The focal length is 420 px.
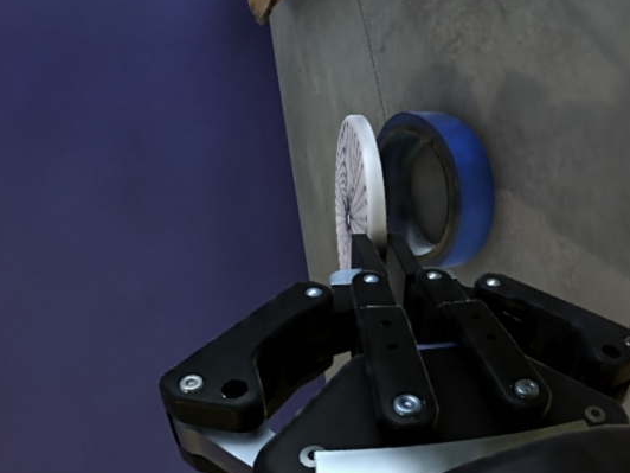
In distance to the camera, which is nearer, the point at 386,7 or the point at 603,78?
the point at 603,78

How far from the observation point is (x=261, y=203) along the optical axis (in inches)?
20.33

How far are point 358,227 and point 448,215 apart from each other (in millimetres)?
57

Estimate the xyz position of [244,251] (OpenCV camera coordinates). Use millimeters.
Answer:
(-85, 18, 503)

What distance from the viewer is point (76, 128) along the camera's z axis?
17.51 inches

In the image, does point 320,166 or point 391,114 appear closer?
point 391,114

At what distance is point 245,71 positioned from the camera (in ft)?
1.73

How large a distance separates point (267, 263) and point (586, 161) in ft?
1.33

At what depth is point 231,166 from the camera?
50.8 cm

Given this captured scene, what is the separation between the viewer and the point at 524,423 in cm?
6.9

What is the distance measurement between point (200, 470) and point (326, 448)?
3.9cm

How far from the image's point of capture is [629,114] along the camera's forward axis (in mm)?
127

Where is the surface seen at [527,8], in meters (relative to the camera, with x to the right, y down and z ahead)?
(0.100, -0.108, 0.161)

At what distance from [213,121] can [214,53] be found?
0.326ft

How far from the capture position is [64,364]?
41.2 centimetres

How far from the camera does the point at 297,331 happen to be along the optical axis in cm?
12.1

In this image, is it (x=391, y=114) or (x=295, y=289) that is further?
(x=391, y=114)
